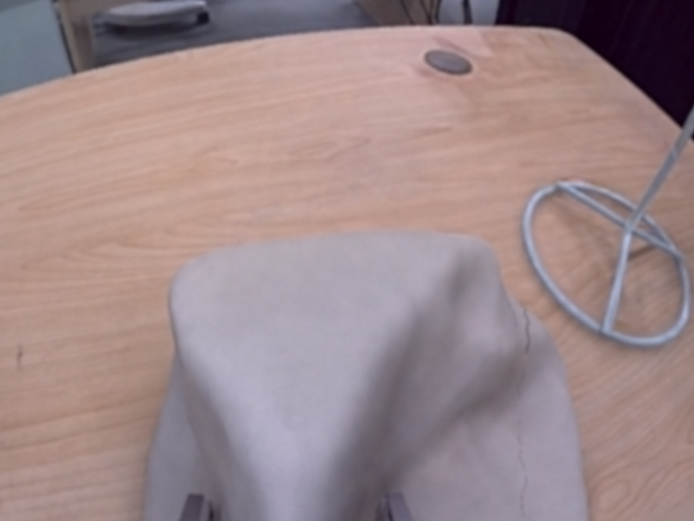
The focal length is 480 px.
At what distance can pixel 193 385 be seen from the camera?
109 millimetres

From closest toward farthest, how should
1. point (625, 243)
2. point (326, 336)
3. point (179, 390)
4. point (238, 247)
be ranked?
point (326, 336)
point (238, 247)
point (179, 390)
point (625, 243)

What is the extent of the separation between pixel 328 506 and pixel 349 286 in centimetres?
6.0

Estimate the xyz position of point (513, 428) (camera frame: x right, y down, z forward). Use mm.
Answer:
(70, 67, 182)

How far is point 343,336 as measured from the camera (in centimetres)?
11.1

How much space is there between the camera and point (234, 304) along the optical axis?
0.398 ft

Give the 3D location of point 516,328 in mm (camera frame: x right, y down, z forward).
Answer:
(69, 27, 187)

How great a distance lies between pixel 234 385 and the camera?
10.0cm

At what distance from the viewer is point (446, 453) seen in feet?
0.511

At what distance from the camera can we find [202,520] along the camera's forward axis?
0.350 ft

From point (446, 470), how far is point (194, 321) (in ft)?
0.331

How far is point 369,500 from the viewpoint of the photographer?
136 millimetres

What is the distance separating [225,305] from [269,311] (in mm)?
13

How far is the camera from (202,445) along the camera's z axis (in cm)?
11.7

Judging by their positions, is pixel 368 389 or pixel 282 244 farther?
pixel 282 244

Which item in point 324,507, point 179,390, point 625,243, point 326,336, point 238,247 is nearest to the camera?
point 324,507

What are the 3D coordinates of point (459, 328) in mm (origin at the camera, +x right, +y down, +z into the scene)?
(36, 21, 152)

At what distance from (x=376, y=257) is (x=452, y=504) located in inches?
3.59

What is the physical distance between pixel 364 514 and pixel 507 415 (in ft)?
0.264

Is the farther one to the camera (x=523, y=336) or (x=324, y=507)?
(x=523, y=336)

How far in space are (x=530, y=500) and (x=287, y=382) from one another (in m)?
0.125

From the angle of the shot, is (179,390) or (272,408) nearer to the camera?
(272,408)

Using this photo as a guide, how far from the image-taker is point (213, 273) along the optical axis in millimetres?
133
